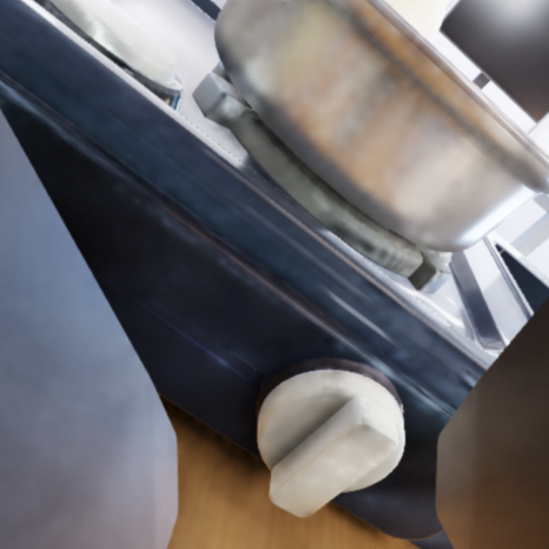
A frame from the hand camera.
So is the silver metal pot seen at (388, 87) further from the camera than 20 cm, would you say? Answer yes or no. no
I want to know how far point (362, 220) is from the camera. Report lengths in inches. Roughly 4.5 in from the viewpoint.
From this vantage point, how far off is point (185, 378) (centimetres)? It's roughly 10.2 cm from the lens.
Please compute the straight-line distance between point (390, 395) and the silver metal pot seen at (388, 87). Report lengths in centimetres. It's about 5.5 cm.
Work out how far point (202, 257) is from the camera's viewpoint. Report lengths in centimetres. 8.9 cm, roughly.
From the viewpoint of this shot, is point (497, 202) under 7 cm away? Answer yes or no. no
